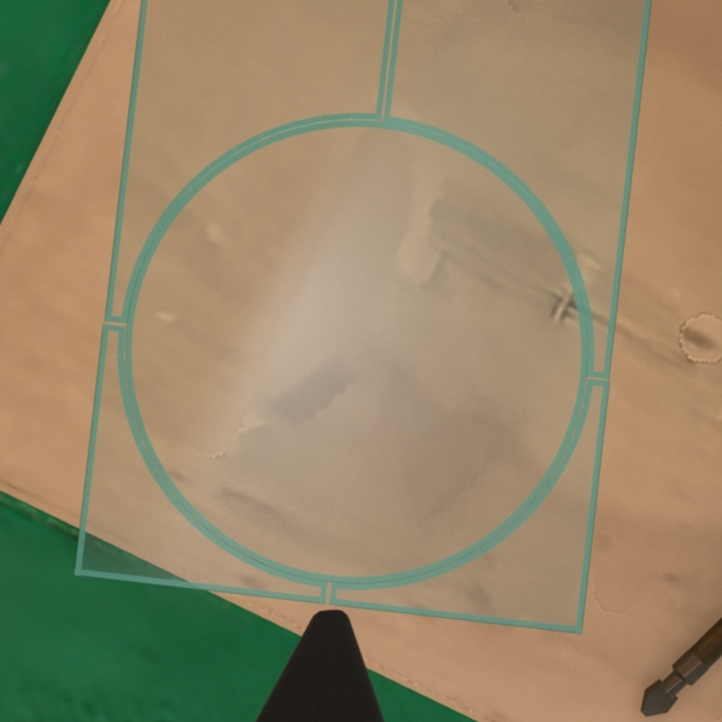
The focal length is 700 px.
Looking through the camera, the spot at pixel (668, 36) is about 11.0 inches away.
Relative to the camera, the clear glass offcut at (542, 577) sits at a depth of 10.9 inches.
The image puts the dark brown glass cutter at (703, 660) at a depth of 10.5 inches.
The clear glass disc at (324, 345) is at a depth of 10.9 inches.
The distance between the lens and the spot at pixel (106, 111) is 11.0 inches.
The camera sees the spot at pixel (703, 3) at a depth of 11.0 inches.
